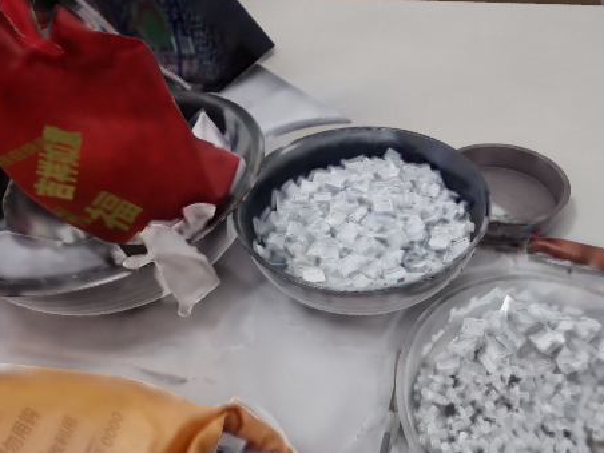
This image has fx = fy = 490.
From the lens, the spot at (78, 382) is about 0.40 meters away.
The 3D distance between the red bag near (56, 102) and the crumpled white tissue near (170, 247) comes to 0.16 meters.
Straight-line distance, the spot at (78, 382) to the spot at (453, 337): 0.33 meters.
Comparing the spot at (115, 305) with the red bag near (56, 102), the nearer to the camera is the red bag near (56, 102).
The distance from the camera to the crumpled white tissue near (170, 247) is 0.46 meters.
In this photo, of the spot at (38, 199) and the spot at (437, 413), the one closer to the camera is the spot at (437, 413).
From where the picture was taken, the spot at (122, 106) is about 0.44 meters away.
